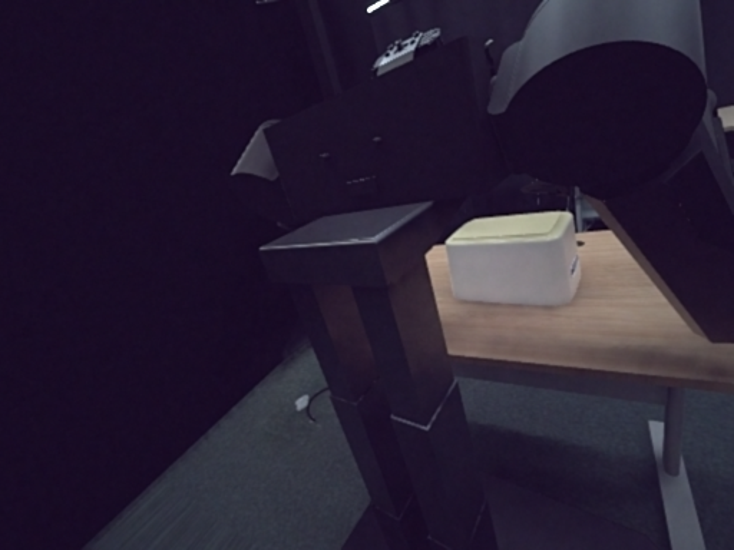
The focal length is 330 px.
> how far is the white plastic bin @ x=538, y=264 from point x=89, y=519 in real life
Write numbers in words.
one hundred seventy-four centimetres
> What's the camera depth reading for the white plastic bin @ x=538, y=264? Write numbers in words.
sixty-six centimetres
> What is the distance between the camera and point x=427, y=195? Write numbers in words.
thirty-one centimetres
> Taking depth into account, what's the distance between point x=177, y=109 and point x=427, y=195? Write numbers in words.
one hundred sixty-nine centimetres
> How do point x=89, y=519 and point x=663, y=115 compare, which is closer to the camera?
point x=663, y=115
